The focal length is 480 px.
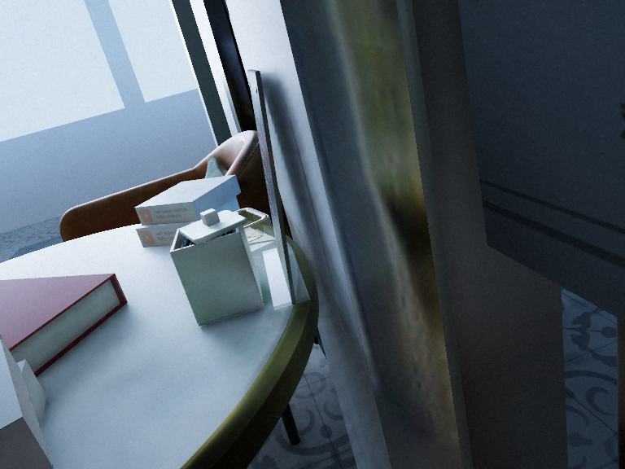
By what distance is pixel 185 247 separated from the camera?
17.66 inches

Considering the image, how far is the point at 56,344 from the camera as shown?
493mm

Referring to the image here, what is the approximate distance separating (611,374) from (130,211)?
142.0 centimetres

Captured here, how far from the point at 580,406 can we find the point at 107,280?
3.728 ft

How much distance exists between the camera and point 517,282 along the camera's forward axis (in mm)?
436

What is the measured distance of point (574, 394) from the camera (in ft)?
3.932

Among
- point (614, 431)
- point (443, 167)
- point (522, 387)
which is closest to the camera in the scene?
point (443, 167)

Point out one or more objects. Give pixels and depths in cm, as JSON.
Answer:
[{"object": "sign stand", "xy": [279, 264], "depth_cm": 56.1}, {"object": "white square jar", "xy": [229, 265], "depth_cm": 46.1}, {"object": "white box", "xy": [202, 191], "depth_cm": 73.1}, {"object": "white jar lid", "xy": [214, 229], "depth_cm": 46.2}]

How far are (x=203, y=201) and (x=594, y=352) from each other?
1.176 m

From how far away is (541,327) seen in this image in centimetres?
46.2

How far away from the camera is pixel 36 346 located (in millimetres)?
473

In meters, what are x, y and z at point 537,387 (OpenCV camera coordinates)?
(0.230, 0.157, 0.488)

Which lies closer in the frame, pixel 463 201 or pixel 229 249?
pixel 463 201

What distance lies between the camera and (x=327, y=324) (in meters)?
0.637

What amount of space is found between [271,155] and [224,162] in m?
1.007

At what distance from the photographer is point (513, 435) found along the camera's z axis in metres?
0.501

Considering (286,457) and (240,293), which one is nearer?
(240,293)

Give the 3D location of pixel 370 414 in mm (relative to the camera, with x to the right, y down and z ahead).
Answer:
(61, 187, 498)
